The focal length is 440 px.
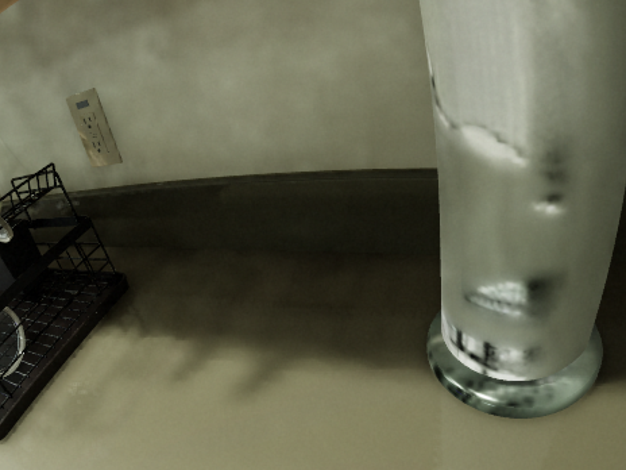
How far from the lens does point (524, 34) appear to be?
0.588 ft

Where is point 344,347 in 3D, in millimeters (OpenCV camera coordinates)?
(30, 105, 403)

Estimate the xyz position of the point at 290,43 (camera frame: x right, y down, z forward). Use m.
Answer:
(-0.022, -0.202, 0.439)

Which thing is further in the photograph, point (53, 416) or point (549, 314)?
point (53, 416)

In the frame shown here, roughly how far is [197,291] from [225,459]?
9.82 inches

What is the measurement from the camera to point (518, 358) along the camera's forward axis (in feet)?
0.94

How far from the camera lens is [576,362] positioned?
0.31 meters

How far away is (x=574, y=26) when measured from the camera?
0.17m

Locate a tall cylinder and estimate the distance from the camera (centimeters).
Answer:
[532, 349], 27.9 centimeters

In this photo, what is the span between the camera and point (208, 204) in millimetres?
567

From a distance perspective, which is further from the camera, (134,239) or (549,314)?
(134,239)

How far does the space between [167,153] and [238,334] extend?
27.5 cm

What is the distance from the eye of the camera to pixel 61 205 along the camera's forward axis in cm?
67.4

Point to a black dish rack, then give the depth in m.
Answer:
[84,296], 0.563 m

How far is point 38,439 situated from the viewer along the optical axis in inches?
13.95

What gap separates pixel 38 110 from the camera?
60.1 centimetres

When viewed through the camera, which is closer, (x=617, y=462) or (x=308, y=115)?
(x=617, y=462)

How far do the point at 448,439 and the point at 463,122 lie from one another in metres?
0.23

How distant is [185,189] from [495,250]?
16.69 inches
